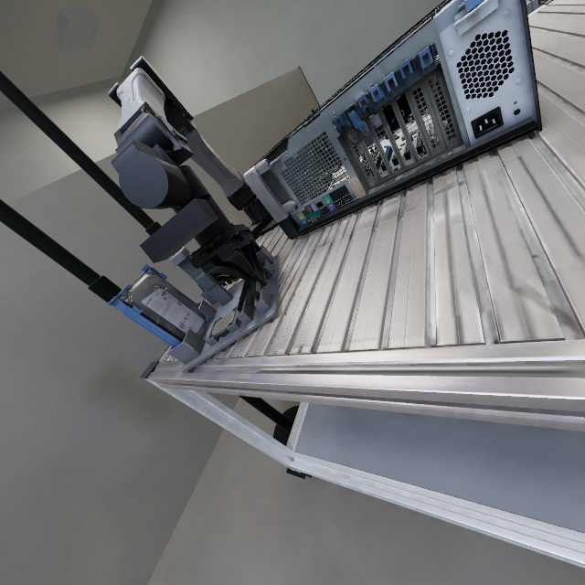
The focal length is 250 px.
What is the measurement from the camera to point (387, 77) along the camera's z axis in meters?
0.329

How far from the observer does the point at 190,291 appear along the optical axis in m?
1.285

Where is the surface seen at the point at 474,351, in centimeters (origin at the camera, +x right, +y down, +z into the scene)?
(13.0, 4.2, 18.0)

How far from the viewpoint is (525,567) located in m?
0.489

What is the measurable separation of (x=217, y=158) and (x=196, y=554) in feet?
4.278

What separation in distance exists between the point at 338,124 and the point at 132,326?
1080 mm

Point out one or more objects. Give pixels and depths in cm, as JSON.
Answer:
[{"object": "grey parts holder", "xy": [251, 317], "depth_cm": 39.8}, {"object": "hard drive", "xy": [158, 311], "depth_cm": 41.9}]

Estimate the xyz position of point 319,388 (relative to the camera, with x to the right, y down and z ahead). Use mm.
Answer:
(26, 93, 244)

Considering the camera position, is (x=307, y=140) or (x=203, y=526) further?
(x=203, y=526)

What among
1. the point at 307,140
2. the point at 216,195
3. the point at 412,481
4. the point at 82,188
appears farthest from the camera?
the point at 216,195

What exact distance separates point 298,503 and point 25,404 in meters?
0.924

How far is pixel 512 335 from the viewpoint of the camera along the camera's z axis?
0.565ft

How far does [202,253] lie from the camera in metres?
0.343

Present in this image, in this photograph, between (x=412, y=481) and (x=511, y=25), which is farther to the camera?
(x=412, y=481)

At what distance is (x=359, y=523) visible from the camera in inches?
27.03

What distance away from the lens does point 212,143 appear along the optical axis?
1595 mm

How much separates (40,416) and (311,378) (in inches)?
41.46

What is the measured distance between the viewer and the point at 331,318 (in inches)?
11.87
